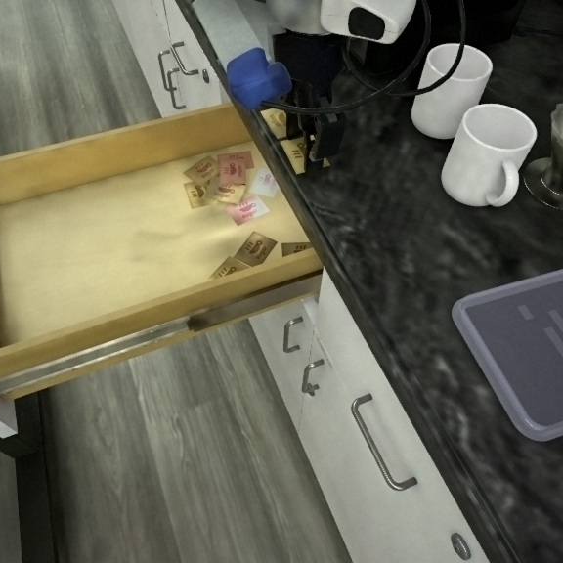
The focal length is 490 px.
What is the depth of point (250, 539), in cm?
115.3
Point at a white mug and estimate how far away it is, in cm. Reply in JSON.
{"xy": [480, 132], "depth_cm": 57.0}
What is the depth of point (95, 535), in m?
1.15
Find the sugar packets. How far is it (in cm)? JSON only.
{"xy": [267, 185], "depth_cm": 79.9}
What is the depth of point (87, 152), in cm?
75.3
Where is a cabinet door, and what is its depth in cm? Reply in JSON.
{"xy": [151, 83], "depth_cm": 178.4}
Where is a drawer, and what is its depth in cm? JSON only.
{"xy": [84, 293], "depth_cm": 68.2}
